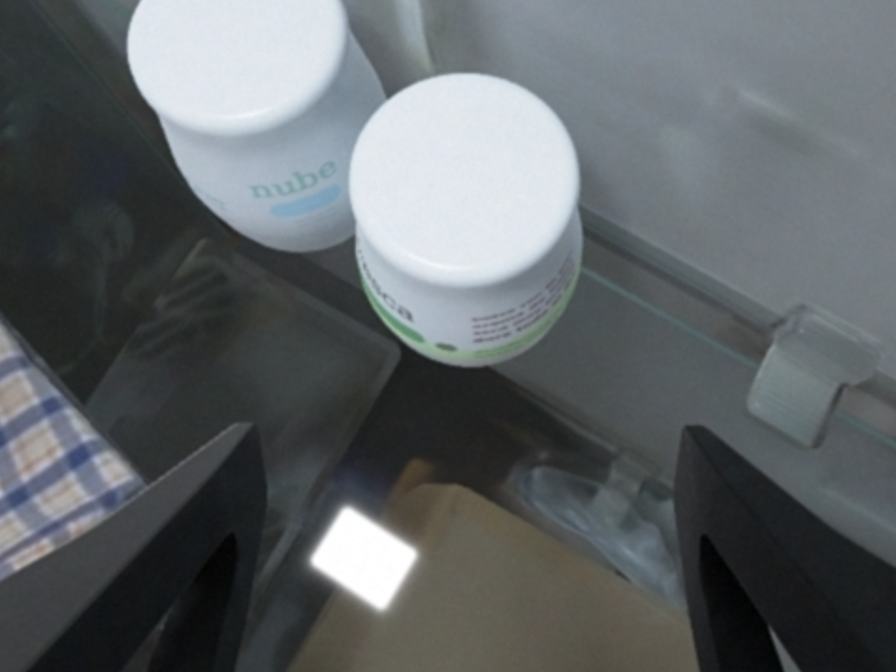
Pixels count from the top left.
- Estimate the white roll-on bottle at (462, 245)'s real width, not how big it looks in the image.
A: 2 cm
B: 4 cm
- B
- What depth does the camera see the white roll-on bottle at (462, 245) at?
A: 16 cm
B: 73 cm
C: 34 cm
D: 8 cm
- A
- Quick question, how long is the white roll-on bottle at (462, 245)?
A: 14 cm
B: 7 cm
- B
